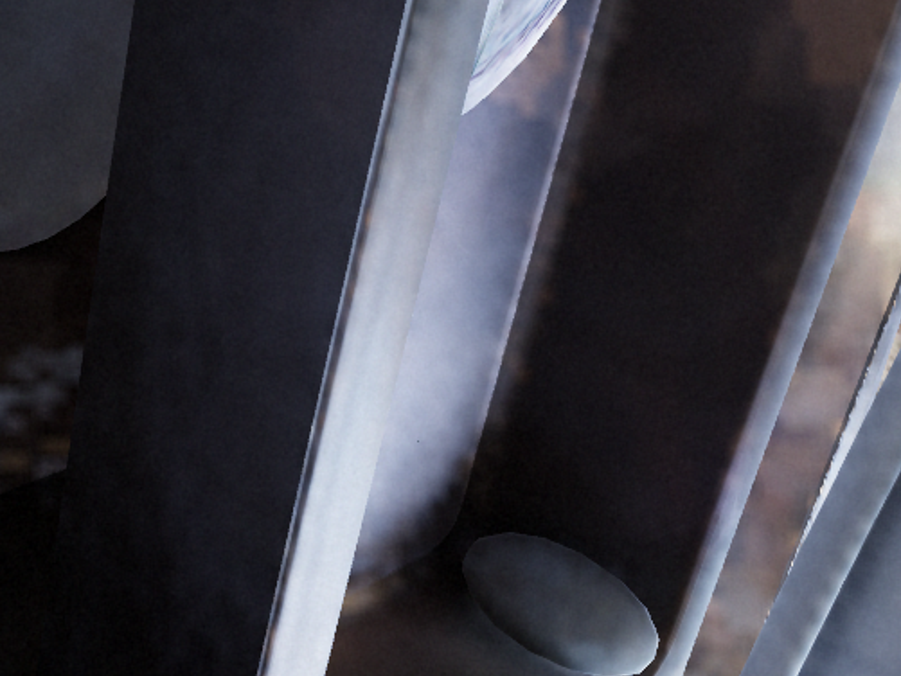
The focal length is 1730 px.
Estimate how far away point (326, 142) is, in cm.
31.7
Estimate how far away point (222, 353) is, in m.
0.349
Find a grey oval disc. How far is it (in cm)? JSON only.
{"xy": [599, 612], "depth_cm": 52.6}
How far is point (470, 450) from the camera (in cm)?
55.6
